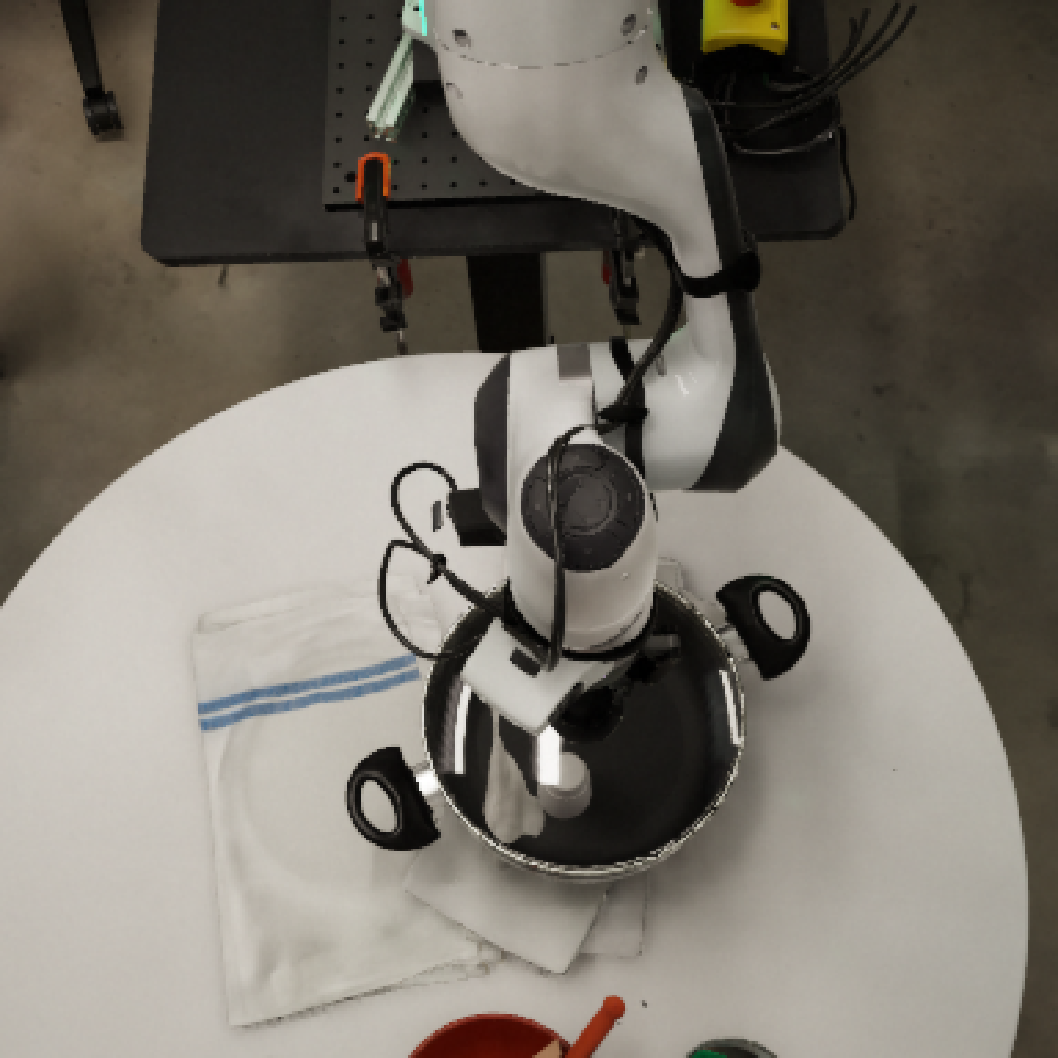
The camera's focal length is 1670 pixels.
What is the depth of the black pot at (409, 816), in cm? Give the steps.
Physical span ≈ 7.9 cm
Edge pixels: (372, 753), (415, 848)
Span in the image = √((415 − 372)² + (848 − 753)²) = 104 px
Distance = focal length × physical span ÷ span in the image = 1670 × 7.9 ÷ 104 = 126.9 cm
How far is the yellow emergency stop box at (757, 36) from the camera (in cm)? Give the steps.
Physical span ≈ 7.0 cm
Edge pixels: (702, 35), (787, 38)
Span in the image = √((787 − 702)² + (38 − 35)²) = 85 px
Distance = focal length × physical span ÷ span in the image = 1670 × 7.0 ÷ 85 = 137.5 cm
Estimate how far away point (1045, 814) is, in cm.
201.8
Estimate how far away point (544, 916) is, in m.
1.311
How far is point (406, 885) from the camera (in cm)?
132.8
